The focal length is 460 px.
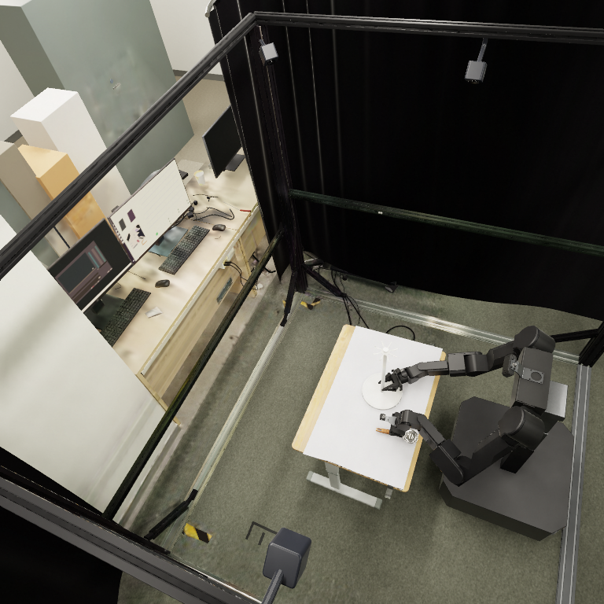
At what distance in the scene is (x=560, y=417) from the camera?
184.4 centimetres

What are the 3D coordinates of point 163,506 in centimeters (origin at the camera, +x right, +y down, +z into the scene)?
(-84.1, 124.1, 277.6)

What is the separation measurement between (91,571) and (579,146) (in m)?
3.249

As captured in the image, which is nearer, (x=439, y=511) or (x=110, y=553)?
(x=110, y=553)

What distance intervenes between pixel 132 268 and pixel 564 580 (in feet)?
9.867

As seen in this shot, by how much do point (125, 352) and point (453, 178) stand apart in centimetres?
214.2

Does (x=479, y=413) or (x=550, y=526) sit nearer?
(x=550, y=526)

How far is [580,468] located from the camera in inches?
103.52

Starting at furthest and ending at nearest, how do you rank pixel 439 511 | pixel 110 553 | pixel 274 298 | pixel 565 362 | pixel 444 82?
pixel 274 298 > pixel 565 362 > pixel 439 511 > pixel 444 82 > pixel 110 553

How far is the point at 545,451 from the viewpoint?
2.493 m

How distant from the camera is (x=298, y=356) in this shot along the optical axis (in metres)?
3.306

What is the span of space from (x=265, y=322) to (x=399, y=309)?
3.339ft

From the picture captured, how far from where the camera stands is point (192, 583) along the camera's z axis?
2.401 ft

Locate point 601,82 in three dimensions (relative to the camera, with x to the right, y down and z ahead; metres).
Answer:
(1.347, -0.986, 2.063)

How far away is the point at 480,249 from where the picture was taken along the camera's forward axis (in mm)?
3034

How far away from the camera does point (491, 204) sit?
2.731 metres

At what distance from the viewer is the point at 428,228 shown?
304.5 cm
